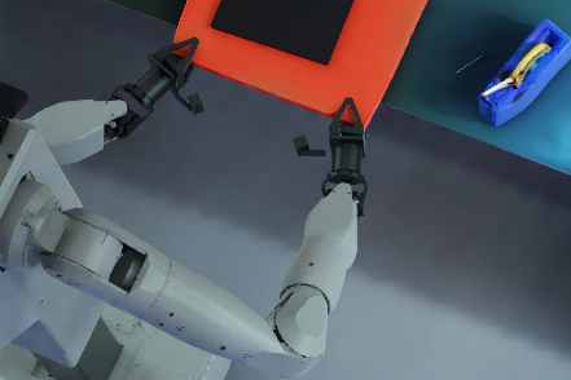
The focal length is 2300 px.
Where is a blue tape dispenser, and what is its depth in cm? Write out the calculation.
Location: (501, 87)
Endpoints: (485, 119), (563, 32)
Span in pixels = √((563 - 485)² + (119 - 32)²) = 117 px
Real span ≈ 22.4 cm
Distance from the camera = focal length · real span / span in pixels = 2300 · 22.4 / 117 = 440.3 cm
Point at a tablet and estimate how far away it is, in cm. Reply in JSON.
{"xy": [263, 20], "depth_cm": 451.2}
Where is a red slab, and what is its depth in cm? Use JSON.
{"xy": [396, 9], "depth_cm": 452.2}
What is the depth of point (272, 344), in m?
3.948
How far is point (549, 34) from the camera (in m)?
4.448
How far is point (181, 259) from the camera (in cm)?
524.3
